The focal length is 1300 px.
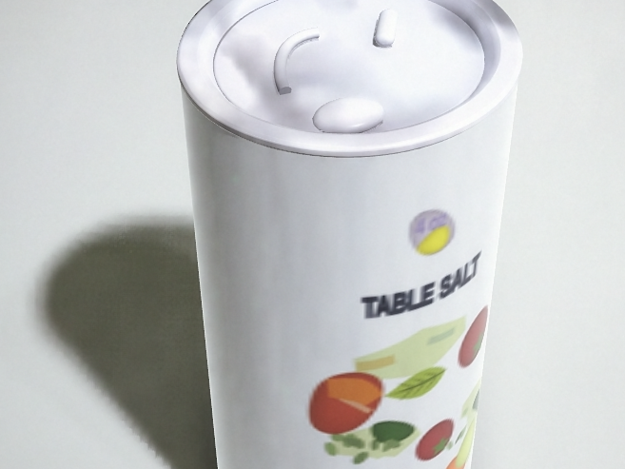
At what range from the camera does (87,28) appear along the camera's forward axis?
32.2 cm

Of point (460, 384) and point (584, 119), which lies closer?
point (460, 384)

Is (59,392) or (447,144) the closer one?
(447,144)

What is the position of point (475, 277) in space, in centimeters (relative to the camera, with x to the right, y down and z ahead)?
(2.1, 0.5, 16.6)

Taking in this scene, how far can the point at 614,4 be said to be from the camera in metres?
0.326

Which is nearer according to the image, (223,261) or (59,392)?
(223,261)

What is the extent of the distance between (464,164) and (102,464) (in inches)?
4.10

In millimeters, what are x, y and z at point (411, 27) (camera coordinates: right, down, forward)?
(12, -26, 161)

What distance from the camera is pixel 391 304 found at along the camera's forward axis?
160 millimetres

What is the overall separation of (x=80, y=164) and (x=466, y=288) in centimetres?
13.9

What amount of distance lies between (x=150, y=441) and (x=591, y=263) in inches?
3.70

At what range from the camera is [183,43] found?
15.7 cm

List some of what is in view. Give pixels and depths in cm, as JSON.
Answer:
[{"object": "white salt canister", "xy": [347, 334], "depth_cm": 16.3}]

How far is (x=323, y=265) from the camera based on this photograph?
15.4 cm

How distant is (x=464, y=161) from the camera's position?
0.487 ft

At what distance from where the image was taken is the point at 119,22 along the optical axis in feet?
1.060

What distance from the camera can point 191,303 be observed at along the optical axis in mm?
252
